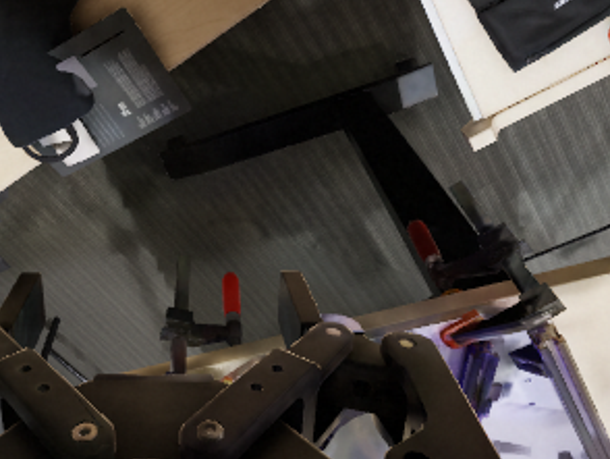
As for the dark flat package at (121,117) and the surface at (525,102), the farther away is the surface at (525,102).
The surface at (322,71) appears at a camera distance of 1.3 meters.
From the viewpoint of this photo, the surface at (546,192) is 1.6 meters away.
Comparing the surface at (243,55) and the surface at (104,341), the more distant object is the surface at (104,341).
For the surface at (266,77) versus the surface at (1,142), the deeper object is the surface at (266,77).
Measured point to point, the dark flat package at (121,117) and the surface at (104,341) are 1.4 meters apart.
